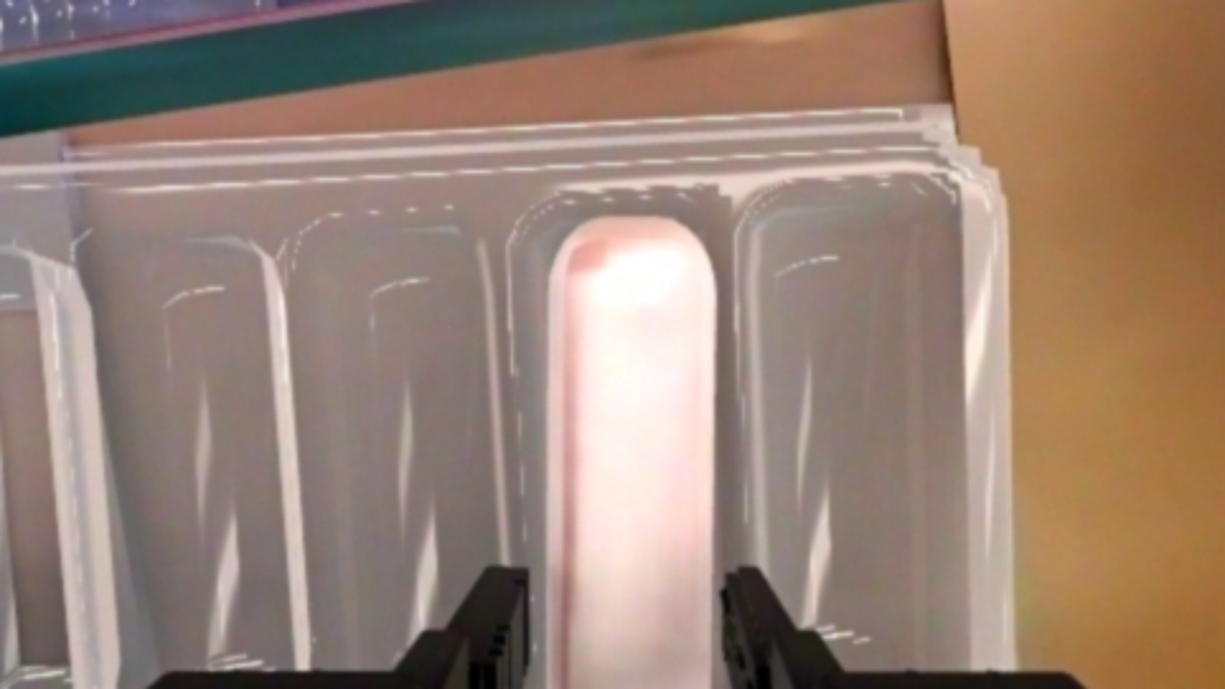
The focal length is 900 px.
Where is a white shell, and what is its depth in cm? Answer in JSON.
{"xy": [608, 418], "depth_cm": 15.7}
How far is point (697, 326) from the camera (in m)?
0.158
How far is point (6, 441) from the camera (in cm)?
19.3
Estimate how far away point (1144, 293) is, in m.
0.192
